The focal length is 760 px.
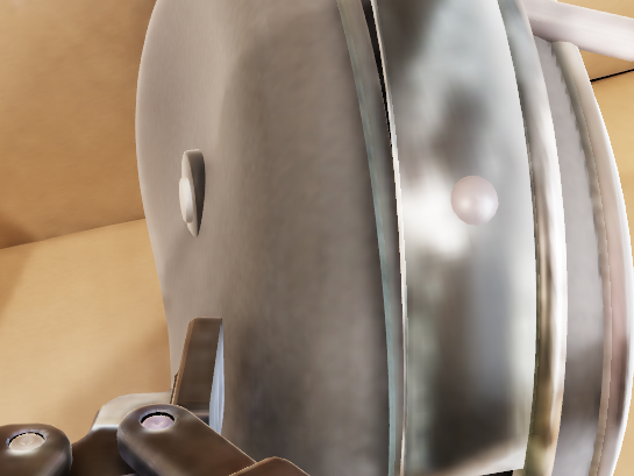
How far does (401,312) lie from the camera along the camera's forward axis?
0.457ft

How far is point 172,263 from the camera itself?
0.252 meters

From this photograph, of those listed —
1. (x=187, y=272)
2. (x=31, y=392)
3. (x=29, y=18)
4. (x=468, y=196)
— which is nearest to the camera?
(x=468, y=196)

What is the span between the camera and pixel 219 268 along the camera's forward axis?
0.587ft

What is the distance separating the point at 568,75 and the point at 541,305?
0.165 ft

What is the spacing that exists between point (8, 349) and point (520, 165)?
0.274 meters

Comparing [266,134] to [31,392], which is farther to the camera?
[31,392]

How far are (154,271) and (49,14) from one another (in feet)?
0.452

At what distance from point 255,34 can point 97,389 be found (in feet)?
0.702

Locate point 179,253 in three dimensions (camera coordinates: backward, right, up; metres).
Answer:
(-0.239, -0.043, -0.005)

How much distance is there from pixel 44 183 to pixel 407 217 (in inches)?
10.71

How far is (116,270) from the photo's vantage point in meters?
0.378

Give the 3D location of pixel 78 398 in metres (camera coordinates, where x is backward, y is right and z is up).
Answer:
(-0.323, -0.103, -0.070)

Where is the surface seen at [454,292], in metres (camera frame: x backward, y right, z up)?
(-0.136, 0.024, -0.010)

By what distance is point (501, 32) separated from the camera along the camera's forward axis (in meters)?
0.147

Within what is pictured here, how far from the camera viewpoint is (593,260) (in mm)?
154

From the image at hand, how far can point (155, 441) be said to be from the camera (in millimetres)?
104

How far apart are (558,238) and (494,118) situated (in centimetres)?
2.4

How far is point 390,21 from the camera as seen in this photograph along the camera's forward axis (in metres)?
0.144

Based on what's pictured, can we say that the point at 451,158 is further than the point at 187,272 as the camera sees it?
No

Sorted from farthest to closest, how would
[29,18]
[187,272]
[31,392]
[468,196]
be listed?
[31,392] > [29,18] > [187,272] > [468,196]

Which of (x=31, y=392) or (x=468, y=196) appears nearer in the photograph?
(x=468, y=196)

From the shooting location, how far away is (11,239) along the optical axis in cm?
39.4
